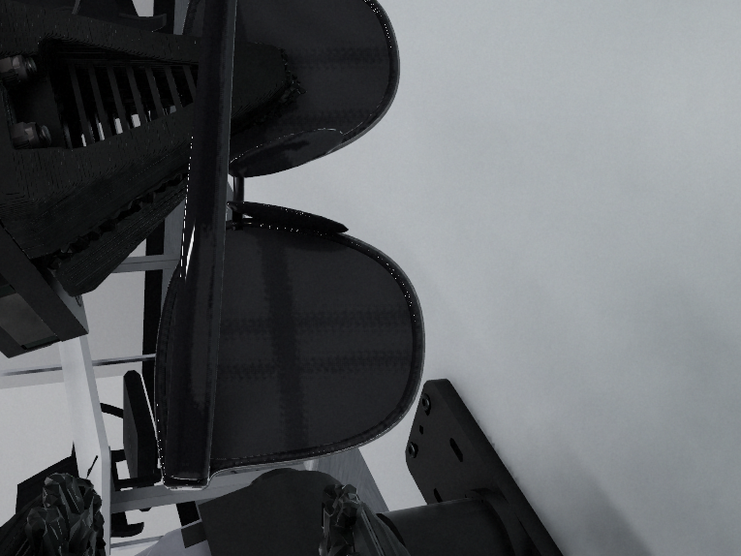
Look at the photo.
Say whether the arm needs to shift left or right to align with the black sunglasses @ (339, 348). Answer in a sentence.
Compared with the jaws, the black sunglasses @ (339, 348) is off to the right.
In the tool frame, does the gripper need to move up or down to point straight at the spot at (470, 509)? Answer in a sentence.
To aim directly at the spot at (470, 509), the end effector must shift, in its own frame, down.
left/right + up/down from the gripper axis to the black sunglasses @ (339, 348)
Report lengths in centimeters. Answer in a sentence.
The in-plane displacement from the gripper axis to the black sunglasses @ (339, 348) amounts to 2.2 cm right and 3.4 cm down.
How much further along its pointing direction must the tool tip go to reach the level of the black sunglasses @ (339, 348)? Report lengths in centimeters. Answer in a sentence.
The gripper's remaining advance to be level with the black sunglasses @ (339, 348) is 9.0 cm.
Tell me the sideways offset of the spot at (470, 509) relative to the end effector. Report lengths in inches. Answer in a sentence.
Compared with the fingertips, the spot at (470, 509) sits off to the side by 4.1 in right.
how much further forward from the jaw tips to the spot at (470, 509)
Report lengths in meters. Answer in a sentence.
The approach depth from the fingertips to the spot at (470, 509) is about 0.254 m.
